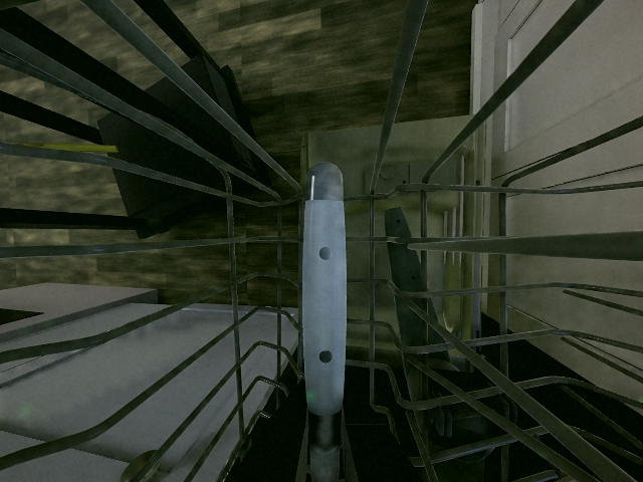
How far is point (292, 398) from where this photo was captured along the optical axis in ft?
0.232

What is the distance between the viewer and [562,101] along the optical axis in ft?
1.232

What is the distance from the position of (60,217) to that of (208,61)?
0.650m

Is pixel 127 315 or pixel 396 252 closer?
pixel 396 252

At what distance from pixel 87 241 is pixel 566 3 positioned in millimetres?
1876

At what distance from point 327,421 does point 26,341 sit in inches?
37.75

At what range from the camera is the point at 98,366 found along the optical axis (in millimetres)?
429

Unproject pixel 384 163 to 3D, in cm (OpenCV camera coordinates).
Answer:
(14.8, -18.3, 45.0)

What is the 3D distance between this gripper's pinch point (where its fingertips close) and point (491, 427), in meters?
0.133

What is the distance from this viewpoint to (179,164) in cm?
61.1

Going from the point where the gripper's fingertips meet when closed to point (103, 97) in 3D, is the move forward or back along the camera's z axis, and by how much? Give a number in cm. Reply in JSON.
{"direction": "back", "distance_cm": 2.9}

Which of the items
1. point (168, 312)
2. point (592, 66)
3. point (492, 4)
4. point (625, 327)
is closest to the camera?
point (168, 312)

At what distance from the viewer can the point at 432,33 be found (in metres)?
0.662

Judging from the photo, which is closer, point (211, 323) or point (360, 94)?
point (211, 323)

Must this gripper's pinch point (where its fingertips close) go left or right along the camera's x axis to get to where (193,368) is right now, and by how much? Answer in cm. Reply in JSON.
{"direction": "left", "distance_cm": 27.8}

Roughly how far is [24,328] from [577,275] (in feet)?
4.500

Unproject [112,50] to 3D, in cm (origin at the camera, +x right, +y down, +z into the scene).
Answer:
(-101.2, -92.0, 92.3)

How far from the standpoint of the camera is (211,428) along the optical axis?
274 mm

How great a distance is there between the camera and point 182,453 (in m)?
0.251

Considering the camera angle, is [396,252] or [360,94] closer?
[396,252]

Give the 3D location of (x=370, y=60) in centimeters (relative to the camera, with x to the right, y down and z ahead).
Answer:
(17.9, -66.4, 70.4)

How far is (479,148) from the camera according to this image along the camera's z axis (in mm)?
401

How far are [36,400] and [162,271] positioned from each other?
65.4cm

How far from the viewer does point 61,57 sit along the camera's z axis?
231mm

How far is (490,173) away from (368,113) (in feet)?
1.484

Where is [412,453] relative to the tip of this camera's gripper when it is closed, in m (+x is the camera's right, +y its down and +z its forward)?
(0.243, 0.504, 0.434)

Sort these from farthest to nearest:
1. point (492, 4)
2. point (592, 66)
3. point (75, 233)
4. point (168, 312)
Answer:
point (75, 233) > point (492, 4) > point (592, 66) > point (168, 312)
